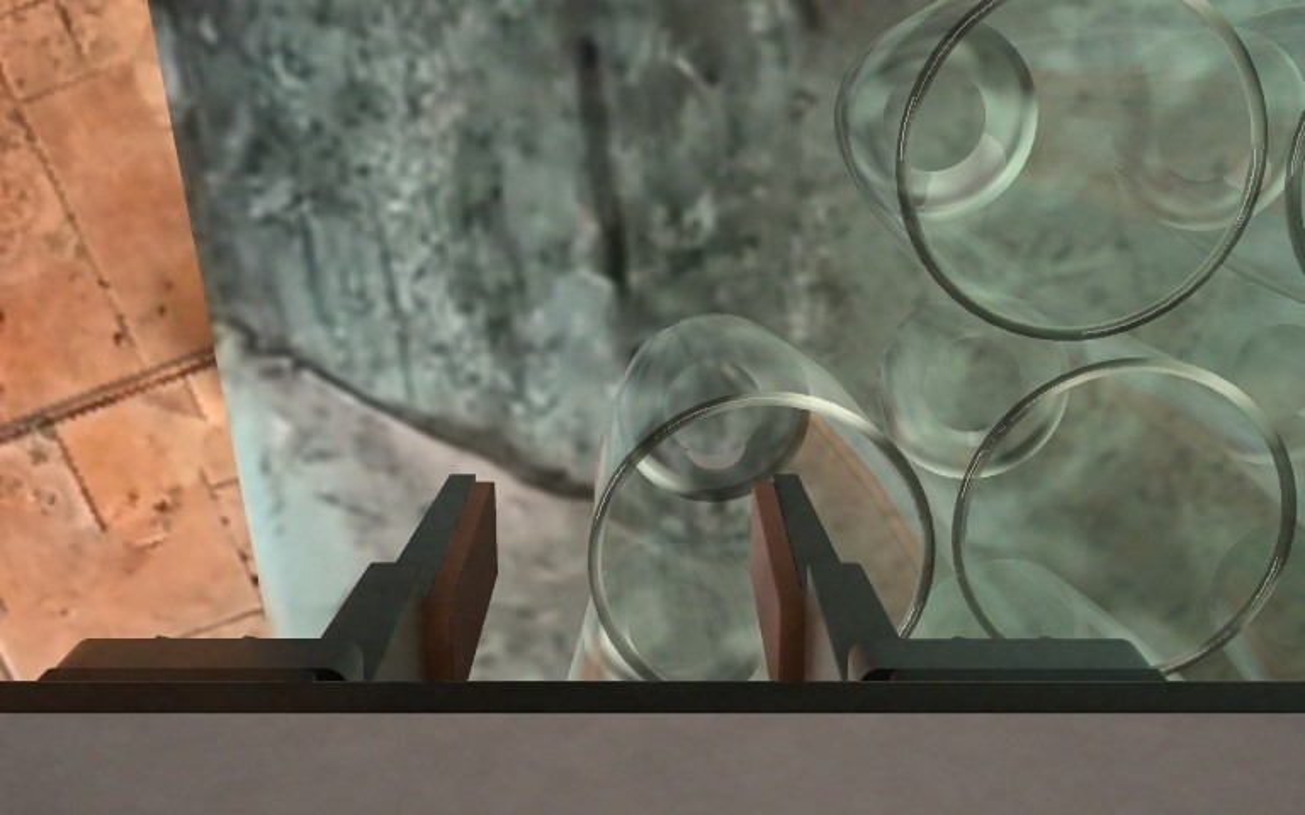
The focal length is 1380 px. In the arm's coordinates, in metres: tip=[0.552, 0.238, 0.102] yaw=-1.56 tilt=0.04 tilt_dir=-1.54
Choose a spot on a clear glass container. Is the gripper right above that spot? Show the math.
Clear glass container: at (1105, 112)
Spot straight below the gripper: (619, 465)
Gap right in the image ~ 0.102 m
Gap up in the image ~ 0.055 m
Image right, in the arm's axes = (cos(yaw), sin(yaw)) = (cos(-1.56), sin(-1.56)) = (0.011, -1.000)
Image up, in the arm's axes = (-sin(yaw), cos(yaw)) = (1.000, 0.011)
Move = gap right * image right + gap up * image up = 0.102 * (0.011, -1.000) + 0.055 * (1.000, 0.011) = (0.056, -0.101) m
Target = tip + move = (0.552, 0.238) + (0.056, -0.101) = (0.608, 0.137) m
Distance to move = sqrt(0.056**2 + (-0.101)**2) = 0.115 m
Lined up (within 0.02 m)? 0.115 >= 0.02, so no
